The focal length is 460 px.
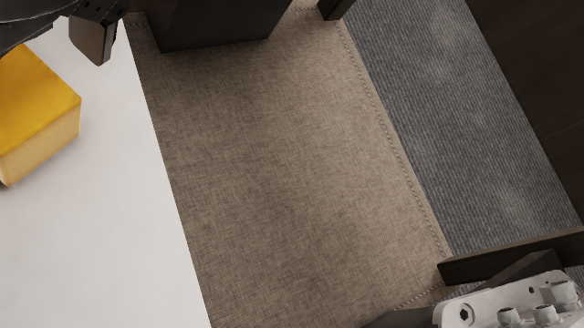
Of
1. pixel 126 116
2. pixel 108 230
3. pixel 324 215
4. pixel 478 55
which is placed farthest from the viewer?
pixel 478 55

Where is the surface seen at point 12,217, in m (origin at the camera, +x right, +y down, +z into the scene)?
(-0.145, 0.028, 0.238)

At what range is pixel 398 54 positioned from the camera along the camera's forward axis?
1370 mm

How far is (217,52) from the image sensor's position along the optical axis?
545 millimetres

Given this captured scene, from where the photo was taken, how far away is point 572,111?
0.383 metres

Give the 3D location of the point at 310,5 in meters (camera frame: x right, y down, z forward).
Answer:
(0.026, -0.218, 0.635)

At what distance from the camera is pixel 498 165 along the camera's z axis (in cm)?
138.8

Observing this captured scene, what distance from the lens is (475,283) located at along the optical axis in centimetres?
119.4

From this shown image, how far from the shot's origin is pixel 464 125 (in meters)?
1.386

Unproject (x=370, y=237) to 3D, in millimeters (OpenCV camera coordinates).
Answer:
(94, 87, 546)

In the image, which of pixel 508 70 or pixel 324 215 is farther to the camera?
pixel 324 215

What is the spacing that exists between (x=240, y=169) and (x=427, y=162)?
2.874ft

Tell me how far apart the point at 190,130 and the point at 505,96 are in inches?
51.90

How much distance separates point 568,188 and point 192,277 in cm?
33.1

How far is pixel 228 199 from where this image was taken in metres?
0.487

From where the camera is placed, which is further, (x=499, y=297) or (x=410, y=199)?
(x=410, y=199)

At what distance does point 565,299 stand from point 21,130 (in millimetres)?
355

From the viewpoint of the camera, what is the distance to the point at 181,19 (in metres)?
0.465

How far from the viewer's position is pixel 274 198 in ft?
1.675

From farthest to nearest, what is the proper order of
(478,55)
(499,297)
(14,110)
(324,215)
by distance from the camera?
(478,55) > (324,215) > (499,297) > (14,110)

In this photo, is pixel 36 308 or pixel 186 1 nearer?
pixel 36 308

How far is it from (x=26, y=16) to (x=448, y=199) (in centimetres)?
124.8

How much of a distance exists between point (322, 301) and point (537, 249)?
8.72 inches
